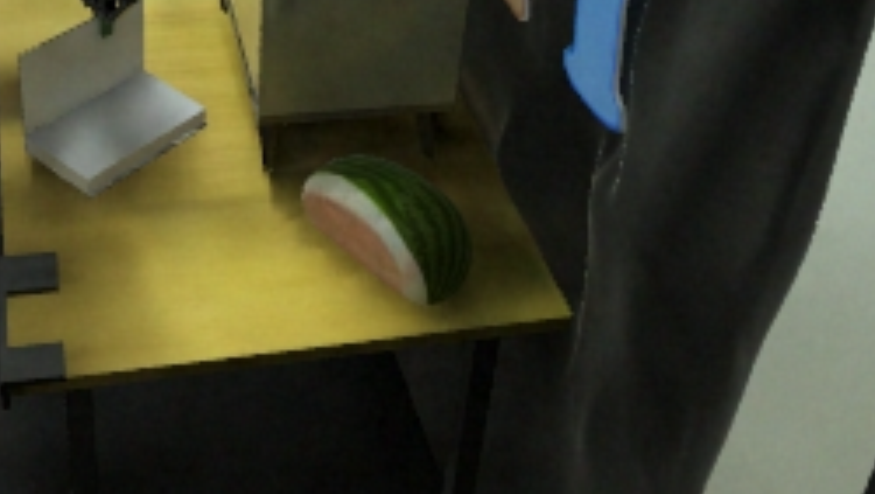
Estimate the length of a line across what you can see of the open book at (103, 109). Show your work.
True size ≈ 24.4 cm
Endpoints: (63, 35), (136, 169)
Size in the image = √((136 − 63)² + (169 − 35)²) = 153 px
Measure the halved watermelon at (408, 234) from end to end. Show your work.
True size ≈ 27.4 cm
Endpoints: (324, 164), (464, 280)
Size in the image = √((464 − 324)² + (280 − 164)²) = 182 px
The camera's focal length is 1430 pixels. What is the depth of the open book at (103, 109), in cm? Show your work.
Distance from the camera = focal length × true size ÷ size in the image = 1430 × 24.4 ÷ 153 = 228.1 cm
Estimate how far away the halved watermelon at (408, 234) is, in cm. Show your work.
Distance from the camera = focal length × true size ÷ size in the image = 1430 × 27.4 ÷ 182 = 215.3 cm
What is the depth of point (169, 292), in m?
2.071
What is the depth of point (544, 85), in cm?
206.1
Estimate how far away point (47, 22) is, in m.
2.639
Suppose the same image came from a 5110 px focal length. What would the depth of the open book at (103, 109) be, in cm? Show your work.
Distance from the camera = focal length × true size ÷ size in the image = 5110 × 24.4 ÷ 153 = 814.9 cm
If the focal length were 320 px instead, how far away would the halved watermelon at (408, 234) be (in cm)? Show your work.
Distance from the camera = focal length × true size ÷ size in the image = 320 × 27.4 ÷ 182 = 48.2 cm
